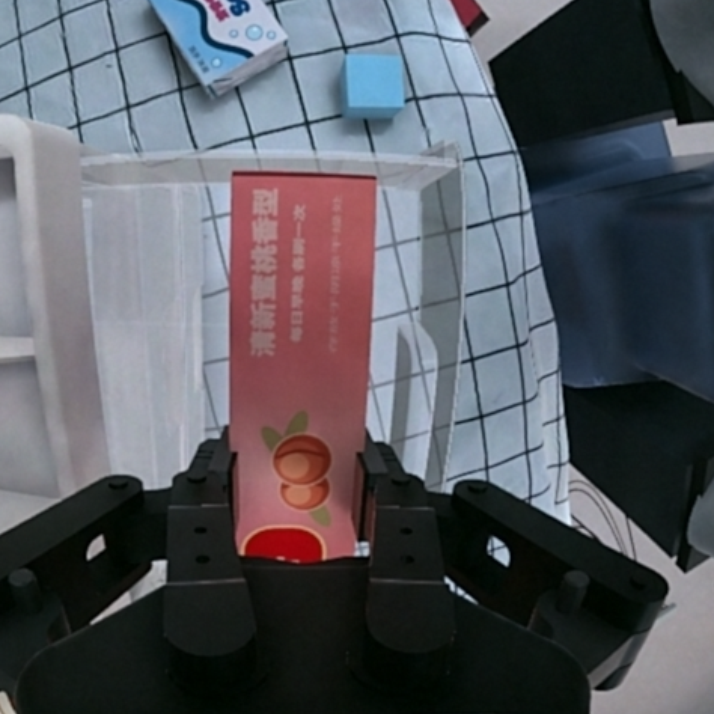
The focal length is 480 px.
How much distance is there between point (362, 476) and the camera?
123 mm

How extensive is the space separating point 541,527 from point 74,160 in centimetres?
15.5

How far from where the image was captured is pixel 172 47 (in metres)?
0.26

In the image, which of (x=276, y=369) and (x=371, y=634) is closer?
(x=371, y=634)

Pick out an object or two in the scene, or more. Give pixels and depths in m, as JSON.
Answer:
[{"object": "light blue cube", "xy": [371, 94], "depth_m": 0.260}, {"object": "red toothpaste box", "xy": [283, 479], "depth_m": 0.133}]

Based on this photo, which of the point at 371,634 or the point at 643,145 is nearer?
the point at 371,634

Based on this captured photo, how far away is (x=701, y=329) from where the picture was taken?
1.278 feet

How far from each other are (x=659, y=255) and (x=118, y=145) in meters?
0.49

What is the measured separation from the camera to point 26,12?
232mm

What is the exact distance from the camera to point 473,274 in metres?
0.34

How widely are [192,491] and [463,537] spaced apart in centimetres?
6.4

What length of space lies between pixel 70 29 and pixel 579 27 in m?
0.48

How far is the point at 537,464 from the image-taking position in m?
0.39

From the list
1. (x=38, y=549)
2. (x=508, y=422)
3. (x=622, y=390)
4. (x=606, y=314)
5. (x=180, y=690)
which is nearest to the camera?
(x=180, y=690)

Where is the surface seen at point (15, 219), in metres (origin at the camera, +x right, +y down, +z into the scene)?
(-0.102, -0.040, 0.114)

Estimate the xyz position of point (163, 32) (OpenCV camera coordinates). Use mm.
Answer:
(-129, -224, 257)

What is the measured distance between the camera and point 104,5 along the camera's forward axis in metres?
0.24

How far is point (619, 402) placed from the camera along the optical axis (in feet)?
1.99
